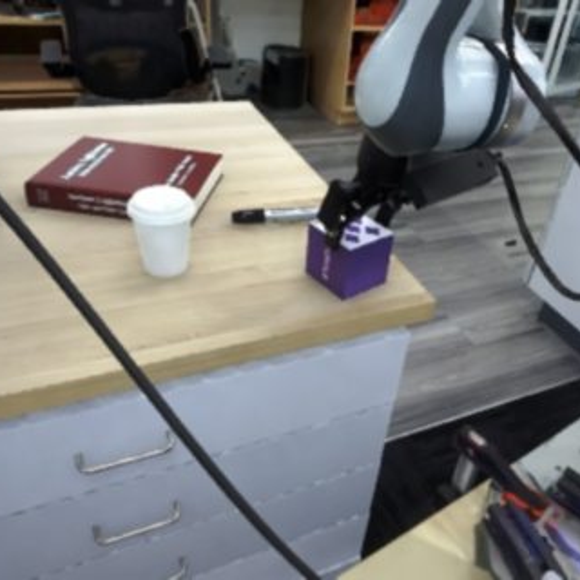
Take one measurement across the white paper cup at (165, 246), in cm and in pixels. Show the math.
Physical size ≈ 5.7 cm
Opposite edges: (141, 248), (188, 246)
Apparent size = sqrt((188 - 141)^2 + (248 - 246)^2) = 47 px
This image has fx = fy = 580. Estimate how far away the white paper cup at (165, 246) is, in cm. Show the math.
Distance = focal length * physical size / apparent size = 580 * 5.7 / 47 = 70.3 cm
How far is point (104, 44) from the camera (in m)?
2.113
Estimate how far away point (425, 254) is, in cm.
259.6
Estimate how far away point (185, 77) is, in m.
2.264
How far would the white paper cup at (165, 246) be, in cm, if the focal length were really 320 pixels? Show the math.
Distance = focal length * physical size / apparent size = 320 * 5.7 / 47 = 38.8 cm
